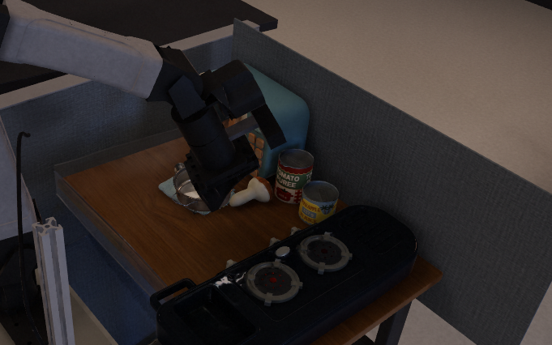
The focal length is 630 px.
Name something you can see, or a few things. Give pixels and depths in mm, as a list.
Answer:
- dark navy toy stove (334, 263): 990 mm
- mushroom (264, 188): 1144 mm

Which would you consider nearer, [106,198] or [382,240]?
[382,240]

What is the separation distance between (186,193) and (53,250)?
1.512ft

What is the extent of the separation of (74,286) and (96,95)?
45.3 cm

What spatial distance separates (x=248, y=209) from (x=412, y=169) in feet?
0.993

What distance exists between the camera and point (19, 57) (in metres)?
0.688

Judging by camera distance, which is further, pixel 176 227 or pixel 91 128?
pixel 91 128

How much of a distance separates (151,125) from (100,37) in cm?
60.9

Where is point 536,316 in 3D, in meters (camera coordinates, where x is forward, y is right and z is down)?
(1.965, 0.814, 0.450)

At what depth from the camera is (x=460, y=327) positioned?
1.091 meters

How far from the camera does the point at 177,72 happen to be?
774 mm

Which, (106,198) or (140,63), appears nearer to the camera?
(140,63)

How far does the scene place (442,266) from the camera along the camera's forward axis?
42.37 inches

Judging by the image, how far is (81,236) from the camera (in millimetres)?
1323

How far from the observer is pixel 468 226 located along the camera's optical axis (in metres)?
1.008

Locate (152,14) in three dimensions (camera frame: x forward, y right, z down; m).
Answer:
(1.719, -0.335, -0.431)

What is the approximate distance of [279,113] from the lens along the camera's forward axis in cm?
115.2

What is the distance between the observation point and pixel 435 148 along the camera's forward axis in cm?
100.8
